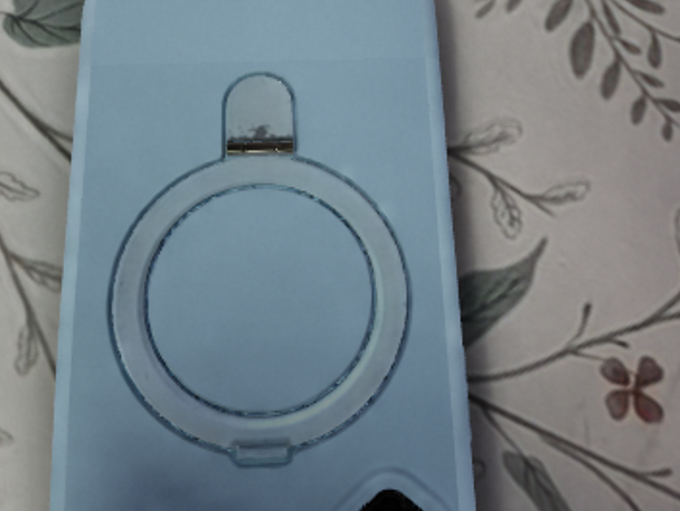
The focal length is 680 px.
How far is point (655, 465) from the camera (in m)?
0.134
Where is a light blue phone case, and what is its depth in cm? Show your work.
Pixel: (303, 357)
Edge pixels: (56, 366), (464, 353)
Size in pixels = sqrt((464 - 56)^2 + (366 - 353)^2) = 408 px
Physical size ≈ 7.4 cm
Distance = focal length * physical size / size in pixels = 680 * 7.4 / 408 = 12.3 cm
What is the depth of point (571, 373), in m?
0.139
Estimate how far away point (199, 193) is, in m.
0.133
